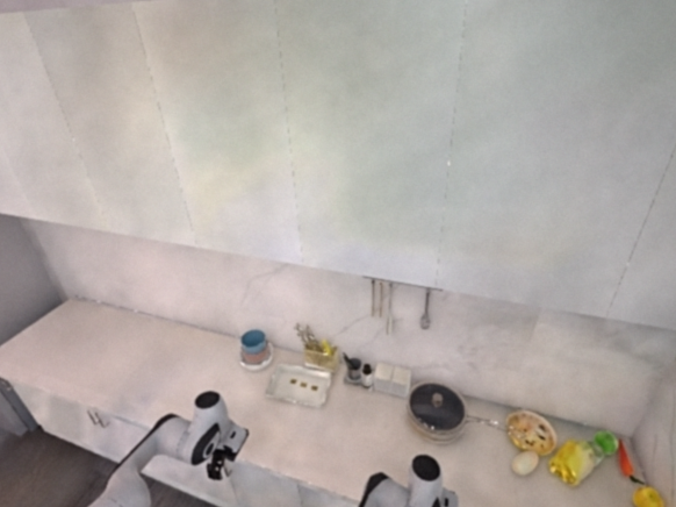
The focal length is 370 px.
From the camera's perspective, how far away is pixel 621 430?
1.65 meters

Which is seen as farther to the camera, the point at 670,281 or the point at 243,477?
the point at 243,477

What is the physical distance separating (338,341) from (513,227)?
1.24m

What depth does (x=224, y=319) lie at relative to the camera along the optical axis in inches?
85.75

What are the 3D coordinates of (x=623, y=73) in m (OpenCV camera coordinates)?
(0.542, -0.343, 0.690)

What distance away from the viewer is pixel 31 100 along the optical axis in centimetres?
122.8

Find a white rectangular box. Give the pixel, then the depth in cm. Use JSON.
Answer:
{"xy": [389, 376], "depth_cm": 182.4}

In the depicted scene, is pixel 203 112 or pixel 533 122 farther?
pixel 203 112

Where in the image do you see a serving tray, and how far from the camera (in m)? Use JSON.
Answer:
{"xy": [318, 381], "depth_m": 1.934}

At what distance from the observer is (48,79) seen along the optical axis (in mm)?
1156

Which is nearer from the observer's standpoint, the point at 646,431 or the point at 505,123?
the point at 505,123

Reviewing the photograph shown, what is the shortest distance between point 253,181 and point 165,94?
1.164 feet

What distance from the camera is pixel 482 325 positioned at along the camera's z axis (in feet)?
5.24

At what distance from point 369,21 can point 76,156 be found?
3.790ft

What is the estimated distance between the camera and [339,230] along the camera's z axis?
1.09 meters

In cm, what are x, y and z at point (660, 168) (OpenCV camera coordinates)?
(65.7, -17.6, 75.3)

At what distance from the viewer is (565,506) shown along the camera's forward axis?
1.44 metres

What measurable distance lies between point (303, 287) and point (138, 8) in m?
1.27

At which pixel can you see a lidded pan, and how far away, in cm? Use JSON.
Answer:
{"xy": [434, 398], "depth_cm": 167.2}

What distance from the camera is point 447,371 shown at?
180.5cm
